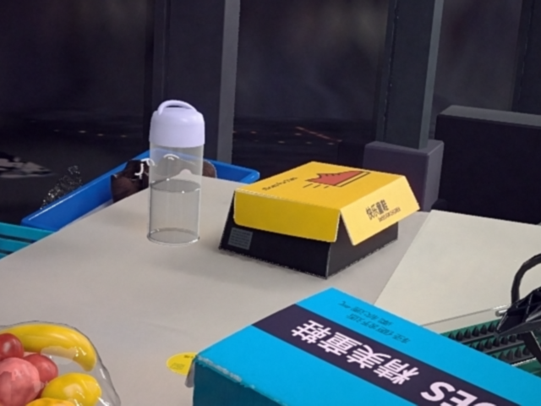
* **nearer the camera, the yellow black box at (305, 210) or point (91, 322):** Point (91, 322)
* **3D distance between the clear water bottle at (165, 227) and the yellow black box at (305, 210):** 17.6 cm
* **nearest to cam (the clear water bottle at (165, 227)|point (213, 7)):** The clear water bottle at (165, 227)
